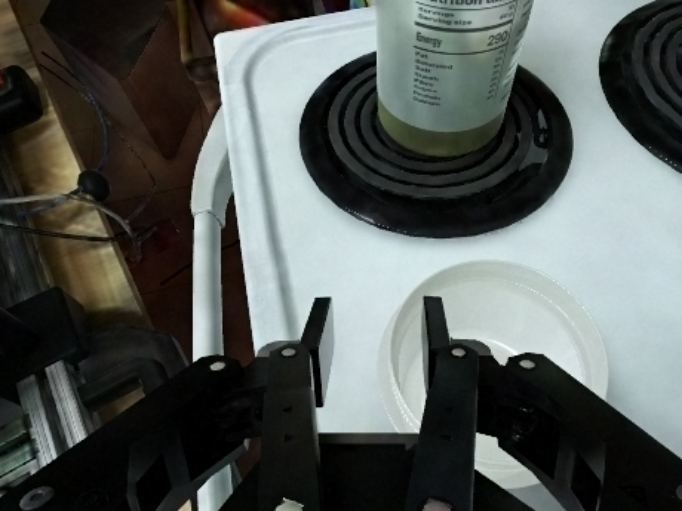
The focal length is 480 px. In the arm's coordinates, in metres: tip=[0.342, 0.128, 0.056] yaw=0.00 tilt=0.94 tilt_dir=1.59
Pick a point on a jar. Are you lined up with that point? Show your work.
Jar: at (448, 64)
Where the gripper would land, going straight down: (381, 351)
Error right in the picture ~ 0.034 m
Error up in the picture ~ 0.145 m
Picture right, in the arm's axes = (cos(yaw), sin(yaw)) = (cos(0.00), sin(0.00)) = (1.000, 0.000)
Picture up, in the arm's axes = (-sin(yaw), cos(yaw)) = (0.000, 1.000)
Move = error right * picture right + error up * picture up = 0.034 * (1.000, 0.000) + 0.145 * (0.000, 1.000) = (0.034, 0.145) m
Goal = tip + move = (0.342, 0.128) + (0.034, 0.145) = (0.376, 0.273) m
Distance to move = sqrt(0.034**2 + 0.145**2) = 0.149 m
Lined up (within 0.02 m)? 0.149 >= 0.02, so no
